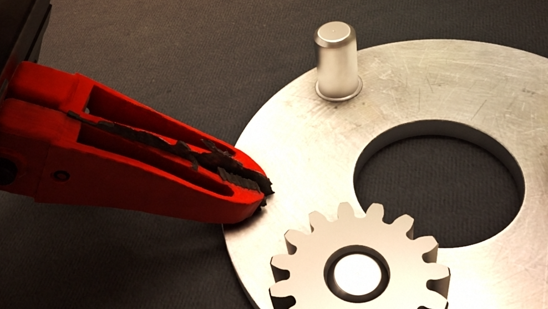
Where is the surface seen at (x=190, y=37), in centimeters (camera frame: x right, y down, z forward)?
(-3.8, -5.3, 27.0)

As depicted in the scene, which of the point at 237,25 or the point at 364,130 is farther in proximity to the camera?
the point at 237,25

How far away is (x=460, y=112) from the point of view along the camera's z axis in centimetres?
20.5

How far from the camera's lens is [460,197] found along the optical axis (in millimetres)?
193

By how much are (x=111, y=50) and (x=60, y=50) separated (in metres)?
0.03

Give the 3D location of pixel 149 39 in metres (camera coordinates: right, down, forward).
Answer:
(-0.058, -0.053, 0.273)

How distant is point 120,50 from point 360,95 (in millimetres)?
119

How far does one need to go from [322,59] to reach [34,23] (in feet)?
0.31

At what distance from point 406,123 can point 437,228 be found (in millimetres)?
39

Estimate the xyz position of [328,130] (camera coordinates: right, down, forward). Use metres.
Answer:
(0.019, -0.008, 0.208)

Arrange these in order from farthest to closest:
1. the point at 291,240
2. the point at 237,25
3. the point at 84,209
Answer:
the point at 237,25, the point at 84,209, the point at 291,240

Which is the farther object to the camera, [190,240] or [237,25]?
[237,25]

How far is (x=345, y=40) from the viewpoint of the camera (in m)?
0.20

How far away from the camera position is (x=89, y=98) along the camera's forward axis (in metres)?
0.17

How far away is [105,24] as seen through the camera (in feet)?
0.94

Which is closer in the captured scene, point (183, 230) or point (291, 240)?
point (291, 240)

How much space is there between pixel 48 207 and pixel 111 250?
0.114 feet

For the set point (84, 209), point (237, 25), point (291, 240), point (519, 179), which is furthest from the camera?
point (237, 25)

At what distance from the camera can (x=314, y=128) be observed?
21.0 centimetres

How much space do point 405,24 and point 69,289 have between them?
6.65 inches

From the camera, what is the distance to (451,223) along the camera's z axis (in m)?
0.19

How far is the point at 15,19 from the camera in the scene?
6.06 inches

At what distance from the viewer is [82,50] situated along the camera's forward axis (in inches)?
10.85
